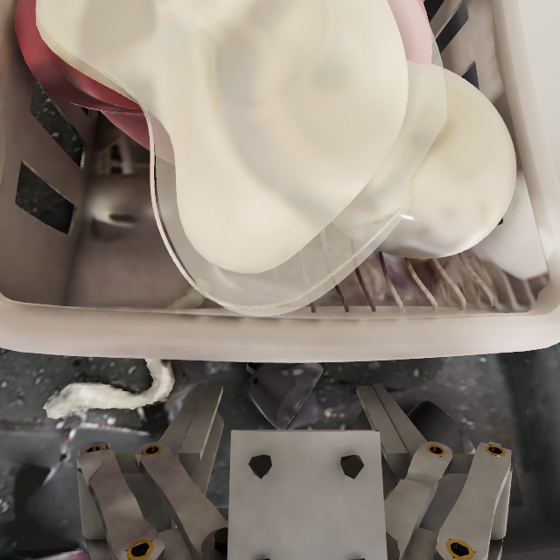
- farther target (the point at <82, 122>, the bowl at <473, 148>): the point at <82, 122>
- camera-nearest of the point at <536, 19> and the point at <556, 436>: the point at <556, 436>
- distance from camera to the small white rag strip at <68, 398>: 22 cm
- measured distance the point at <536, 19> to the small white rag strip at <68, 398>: 66 cm
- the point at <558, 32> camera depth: 52 cm
